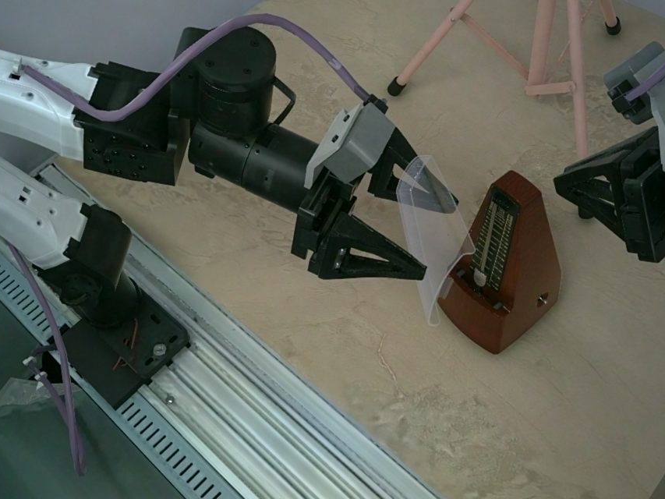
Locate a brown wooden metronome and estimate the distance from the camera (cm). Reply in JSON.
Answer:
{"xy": [494, 292], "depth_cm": 76.9}

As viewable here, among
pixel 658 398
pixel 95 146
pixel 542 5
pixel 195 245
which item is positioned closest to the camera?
pixel 95 146

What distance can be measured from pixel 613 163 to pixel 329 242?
202 mm

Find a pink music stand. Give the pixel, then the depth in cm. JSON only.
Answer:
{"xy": [538, 60], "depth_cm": 90.8}

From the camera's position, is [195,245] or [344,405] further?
[195,245]

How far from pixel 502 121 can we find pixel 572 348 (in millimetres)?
322

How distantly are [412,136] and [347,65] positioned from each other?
0.160 m

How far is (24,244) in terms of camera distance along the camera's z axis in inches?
28.61

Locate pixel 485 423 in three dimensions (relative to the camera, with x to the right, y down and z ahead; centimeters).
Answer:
(15.2, 17.3, 76.9)

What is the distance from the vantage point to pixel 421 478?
74.5 centimetres

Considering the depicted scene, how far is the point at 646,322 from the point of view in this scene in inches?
31.89

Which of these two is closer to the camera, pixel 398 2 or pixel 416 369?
pixel 416 369

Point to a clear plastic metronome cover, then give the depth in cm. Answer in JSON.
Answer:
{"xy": [437, 211], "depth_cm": 60.1}

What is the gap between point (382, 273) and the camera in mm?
578

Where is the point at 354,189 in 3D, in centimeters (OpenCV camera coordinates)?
(1.6, -4.5, 57.7)

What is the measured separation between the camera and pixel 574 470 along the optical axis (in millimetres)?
735

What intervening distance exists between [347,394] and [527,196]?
0.281m

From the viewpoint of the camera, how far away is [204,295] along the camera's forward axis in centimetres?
91.8

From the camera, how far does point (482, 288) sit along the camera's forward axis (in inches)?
30.92

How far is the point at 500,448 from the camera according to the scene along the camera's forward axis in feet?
2.472
